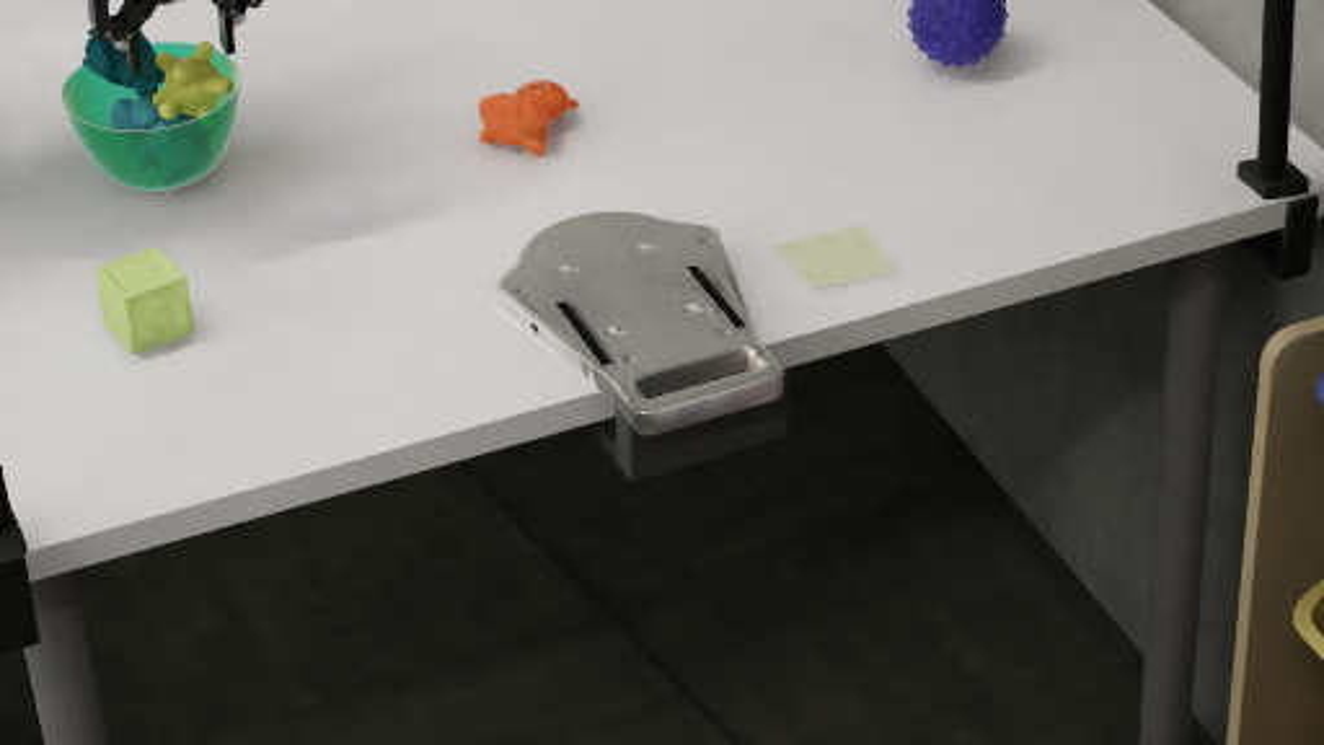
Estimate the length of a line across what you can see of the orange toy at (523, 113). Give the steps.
Actual size ≈ 6.9 cm
Opposite edges: (478, 102), (555, 121)
Size in pixels = sqrt((555 - 478)^2 + (121 - 102)^2) = 79 px
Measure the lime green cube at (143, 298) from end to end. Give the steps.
Actual size ≈ 7.4 cm
Opposite edges: (128, 256), (160, 343)
Size in pixels = sqrt((160 - 128)^2 + (343 - 256)^2) = 93 px
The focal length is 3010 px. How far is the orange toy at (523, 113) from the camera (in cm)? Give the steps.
Distance = focal length * actual size / size in pixels = 3010 * 6.9 / 79 = 262.9 cm
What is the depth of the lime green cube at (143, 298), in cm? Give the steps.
Distance = focal length * actual size / size in pixels = 3010 * 7.4 / 93 = 239.5 cm
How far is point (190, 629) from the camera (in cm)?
323.8
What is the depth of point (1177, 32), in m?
2.707
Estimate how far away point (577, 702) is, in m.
3.116
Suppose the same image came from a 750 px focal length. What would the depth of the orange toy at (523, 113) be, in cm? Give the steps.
Distance = focal length * actual size / size in pixels = 750 * 6.9 / 79 = 65.5 cm
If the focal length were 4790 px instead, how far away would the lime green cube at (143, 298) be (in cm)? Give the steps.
Distance = focal length * actual size / size in pixels = 4790 * 7.4 / 93 = 381.1 cm
